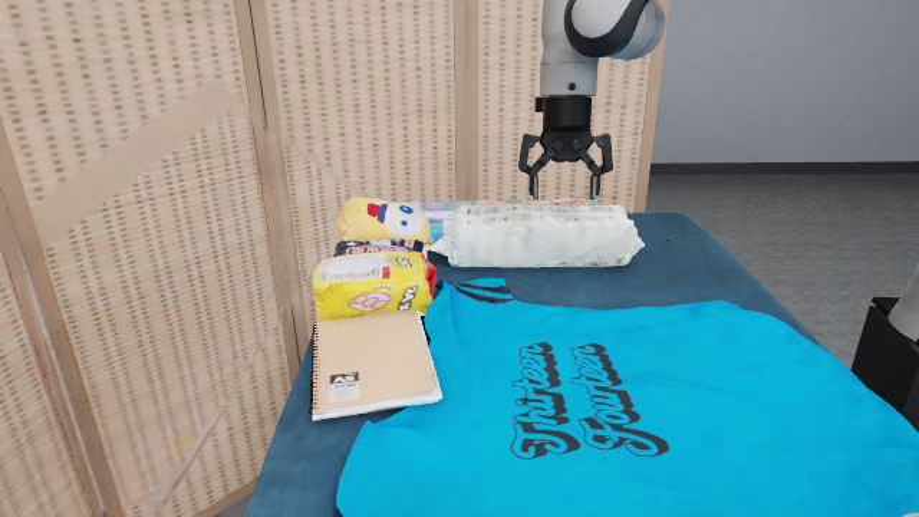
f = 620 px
What's the overall length of the white tissue pack near (527,247)?
[A] 33.5 centimetres [B] 19.8 centimetres
Answer: [A] 33.5 centimetres
Along the viewing direction, how far away is the yellow plush toy?
[A] 106.9 centimetres [B] 219.8 centimetres
Answer: [A] 106.9 centimetres
